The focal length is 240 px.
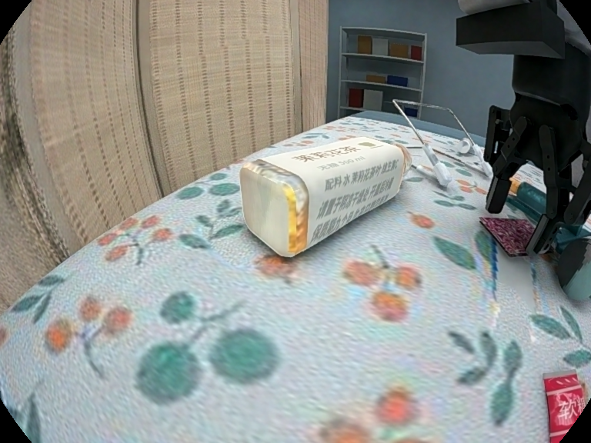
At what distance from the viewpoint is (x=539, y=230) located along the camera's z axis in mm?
114

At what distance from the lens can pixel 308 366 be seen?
0.298 feet

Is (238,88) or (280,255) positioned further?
(238,88)

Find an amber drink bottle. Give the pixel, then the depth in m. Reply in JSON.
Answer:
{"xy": [288, 217], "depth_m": 0.129}

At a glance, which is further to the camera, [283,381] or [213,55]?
[213,55]

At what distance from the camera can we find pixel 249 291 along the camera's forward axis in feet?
0.417

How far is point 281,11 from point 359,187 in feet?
2.311

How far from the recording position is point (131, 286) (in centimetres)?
12.4

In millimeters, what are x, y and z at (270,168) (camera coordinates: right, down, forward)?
(-15, -31, 139)

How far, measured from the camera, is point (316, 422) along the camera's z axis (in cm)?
6.9

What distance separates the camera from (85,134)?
0.680 ft

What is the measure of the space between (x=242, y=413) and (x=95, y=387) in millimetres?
76

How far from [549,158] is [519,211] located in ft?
0.517

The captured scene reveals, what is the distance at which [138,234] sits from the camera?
0.562 ft

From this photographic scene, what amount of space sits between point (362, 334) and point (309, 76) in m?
1.395

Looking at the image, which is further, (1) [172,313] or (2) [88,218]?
(2) [88,218]

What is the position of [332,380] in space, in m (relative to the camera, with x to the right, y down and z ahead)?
(0.016, 0.068, 0.085)

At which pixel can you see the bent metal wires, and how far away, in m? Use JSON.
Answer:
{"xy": [445, 177], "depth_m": 0.238}

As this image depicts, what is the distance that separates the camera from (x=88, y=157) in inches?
8.56

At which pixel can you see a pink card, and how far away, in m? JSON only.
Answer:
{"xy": [515, 236], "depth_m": 0.157}
